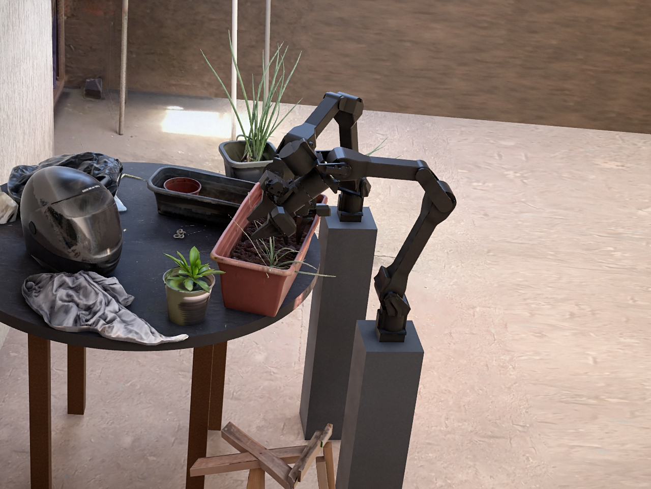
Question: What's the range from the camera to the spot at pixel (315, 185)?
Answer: Approx. 2.68 metres

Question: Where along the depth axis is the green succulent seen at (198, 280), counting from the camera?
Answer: Approx. 2.86 metres

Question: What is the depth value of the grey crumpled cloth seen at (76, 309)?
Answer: Approx. 2.82 metres

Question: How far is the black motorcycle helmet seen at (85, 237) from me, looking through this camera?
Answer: Approx. 2.94 metres

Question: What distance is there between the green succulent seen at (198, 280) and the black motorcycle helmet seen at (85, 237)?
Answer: Approx. 0.31 metres

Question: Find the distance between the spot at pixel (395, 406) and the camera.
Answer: Approx. 2.95 metres

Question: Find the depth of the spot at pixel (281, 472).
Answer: Approx. 2.69 metres

